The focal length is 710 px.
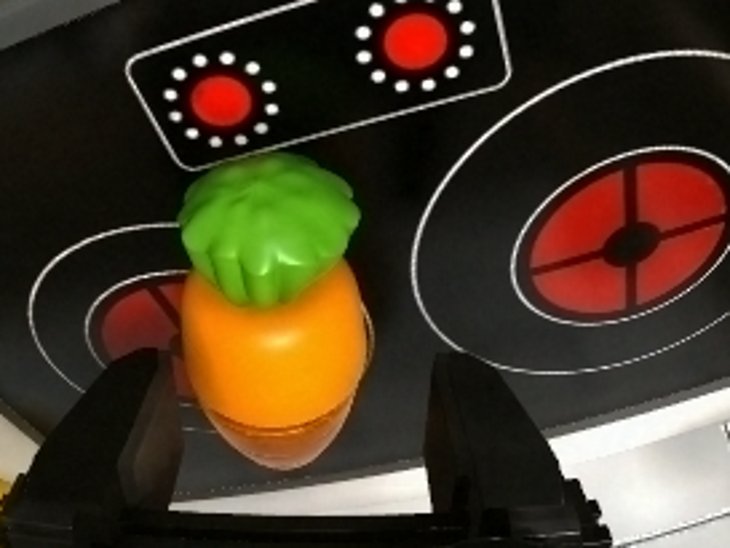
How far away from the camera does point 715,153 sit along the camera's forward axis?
143 millimetres

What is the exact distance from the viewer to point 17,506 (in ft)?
0.304

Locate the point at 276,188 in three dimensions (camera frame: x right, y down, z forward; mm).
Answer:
(-15, -14, 115)

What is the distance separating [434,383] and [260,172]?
0.166ft

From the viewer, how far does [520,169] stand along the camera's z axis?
0.466 ft

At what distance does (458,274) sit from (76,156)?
8.9cm

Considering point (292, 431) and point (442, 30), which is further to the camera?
point (292, 431)

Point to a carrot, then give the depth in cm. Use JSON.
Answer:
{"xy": [292, 450], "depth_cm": 14.7}

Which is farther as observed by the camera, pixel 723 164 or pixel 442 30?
pixel 723 164

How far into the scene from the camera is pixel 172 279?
0.525 ft

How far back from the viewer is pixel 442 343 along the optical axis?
0.186 metres

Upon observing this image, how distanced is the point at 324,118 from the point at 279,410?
0.056 metres

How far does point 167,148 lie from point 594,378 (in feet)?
0.471

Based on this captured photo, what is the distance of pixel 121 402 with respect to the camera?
0.118 m

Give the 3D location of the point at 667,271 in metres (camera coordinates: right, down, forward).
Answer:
(0.078, 0.001, 0.172)

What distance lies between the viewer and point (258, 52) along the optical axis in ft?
0.385

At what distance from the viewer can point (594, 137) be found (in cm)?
13.7
